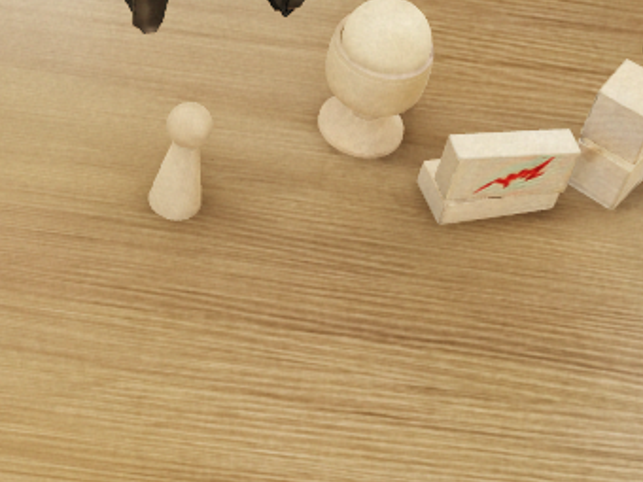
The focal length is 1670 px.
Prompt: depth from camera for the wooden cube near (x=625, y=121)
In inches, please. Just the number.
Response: 31.0

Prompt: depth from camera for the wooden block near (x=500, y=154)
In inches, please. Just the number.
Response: 30.2

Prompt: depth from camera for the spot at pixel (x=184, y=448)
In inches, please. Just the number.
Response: 26.9

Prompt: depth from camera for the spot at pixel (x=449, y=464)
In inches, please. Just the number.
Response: 27.7

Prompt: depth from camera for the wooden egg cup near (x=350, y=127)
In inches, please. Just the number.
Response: 31.7

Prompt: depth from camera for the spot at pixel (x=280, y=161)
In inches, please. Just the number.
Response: 31.4

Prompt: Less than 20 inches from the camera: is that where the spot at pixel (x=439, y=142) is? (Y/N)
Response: N

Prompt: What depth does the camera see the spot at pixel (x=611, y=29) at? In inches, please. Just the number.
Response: 35.8

